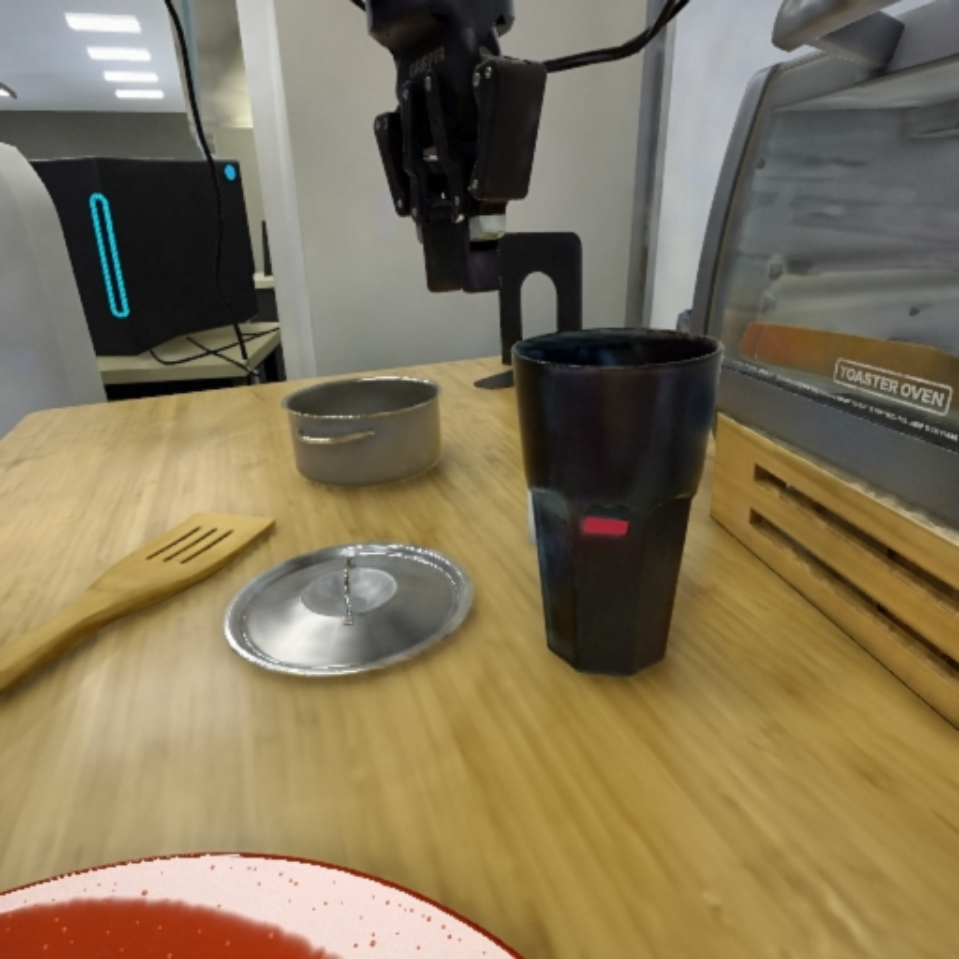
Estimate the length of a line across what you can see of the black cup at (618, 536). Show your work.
Real size ~ 14.4 cm
Opposite edges: (618, 328), (618, 676)
Size in pixels = 676 - 328 = 348 px
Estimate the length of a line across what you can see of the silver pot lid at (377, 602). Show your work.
Real size ~ 11.9 cm
Opposite edges: (222, 634), (471, 584)
Size in pixels = sqrt((471 - 222)**2 + (634 - 584)**2) = 254 px
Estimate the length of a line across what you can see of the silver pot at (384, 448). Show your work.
Real size ~ 10.9 cm
Opposite edges: (290, 431), (441, 431)
Size in pixels = 441 - 290 = 151 px
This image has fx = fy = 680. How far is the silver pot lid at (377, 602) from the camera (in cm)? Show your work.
Distance = focal length * real size / size in pixels = 680 * 11.9 / 254 = 31.9 cm
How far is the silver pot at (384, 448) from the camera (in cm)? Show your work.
Distance = focal length * real size / size in pixels = 680 * 10.9 / 151 = 49.1 cm
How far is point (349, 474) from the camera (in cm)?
47.8
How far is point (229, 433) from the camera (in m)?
0.632
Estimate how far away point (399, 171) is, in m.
0.397
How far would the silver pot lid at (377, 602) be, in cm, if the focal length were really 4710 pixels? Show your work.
Distance = focal length * real size / size in pixels = 4710 * 11.9 / 254 = 220.7 cm
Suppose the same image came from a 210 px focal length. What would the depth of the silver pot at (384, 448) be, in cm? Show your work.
Distance = focal length * real size / size in pixels = 210 * 10.9 / 151 = 15.2 cm
